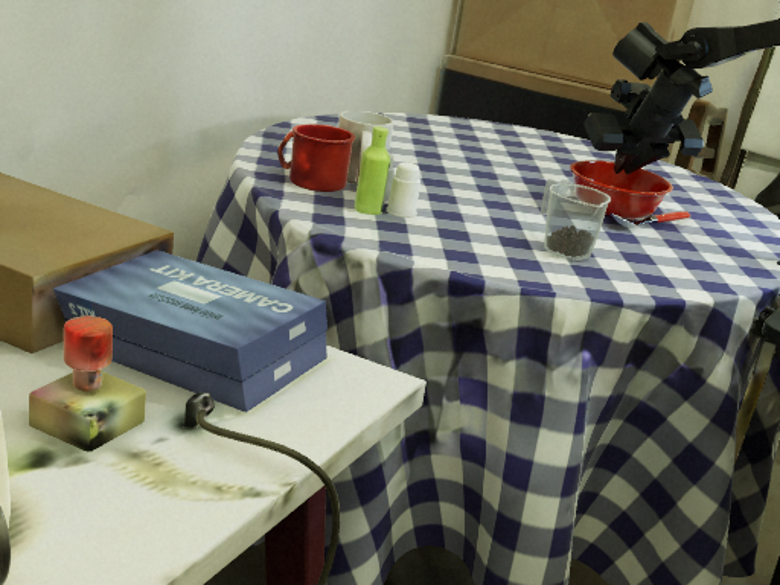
Query: Measure the width of the red mug @ column 314, row 162 from the image.
A. 0.08 m B. 0.11 m C. 0.04 m D. 0.05 m
Result: B
Query: Measure the width of the green bottle from the image.
A. 0.03 m B. 0.04 m C. 0.02 m
Result: B
Query: Longest side of the green bottle — how long?
A. 0.12 m B. 1.25 m C. 0.27 m D. 0.58 m
Result: A
Query: Tell me the distance between the clear measuring cup @ column 572, row 227 and the blue carton @ column 183, row 326.
A. 0.66 m B. 1.17 m
Result: A
Query: If you measured straight from the green bottle @ column 374, row 203 to the emergency stop button @ column 86, row 395 with a ruler, what would you get?
A. 2.87 m B. 0.70 m C. 0.35 m D. 1.42 m
Result: B
